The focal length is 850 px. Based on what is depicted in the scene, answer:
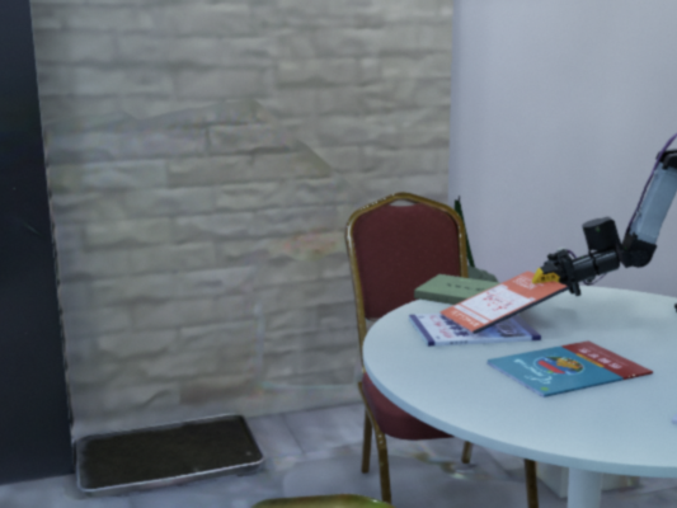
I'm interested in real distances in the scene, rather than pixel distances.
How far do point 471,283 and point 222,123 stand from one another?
44.67 inches

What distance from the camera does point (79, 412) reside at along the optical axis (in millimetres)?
3009

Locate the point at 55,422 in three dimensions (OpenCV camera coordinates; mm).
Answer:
(-919, 546, 2759)

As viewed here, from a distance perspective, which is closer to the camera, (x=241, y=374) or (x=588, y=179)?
(x=241, y=374)

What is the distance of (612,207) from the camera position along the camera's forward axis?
3848 millimetres

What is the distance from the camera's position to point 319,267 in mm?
3177

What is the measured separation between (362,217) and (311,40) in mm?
702

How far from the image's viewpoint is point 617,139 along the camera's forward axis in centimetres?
377.0

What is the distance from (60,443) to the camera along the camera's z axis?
9.128ft

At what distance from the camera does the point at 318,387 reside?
3.30 m

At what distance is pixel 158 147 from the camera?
2.88 meters

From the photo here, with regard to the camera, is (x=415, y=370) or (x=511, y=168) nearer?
(x=415, y=370)

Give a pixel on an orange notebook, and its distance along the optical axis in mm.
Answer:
(470, 318), 1971 mm

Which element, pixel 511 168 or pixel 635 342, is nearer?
pixel 635 342

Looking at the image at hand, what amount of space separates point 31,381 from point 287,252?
98.5cm

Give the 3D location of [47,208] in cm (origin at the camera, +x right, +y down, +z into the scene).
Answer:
(-88.6, -13.7, 259.3)

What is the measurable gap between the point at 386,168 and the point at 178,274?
856mm

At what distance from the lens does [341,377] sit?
331.8 centimetres
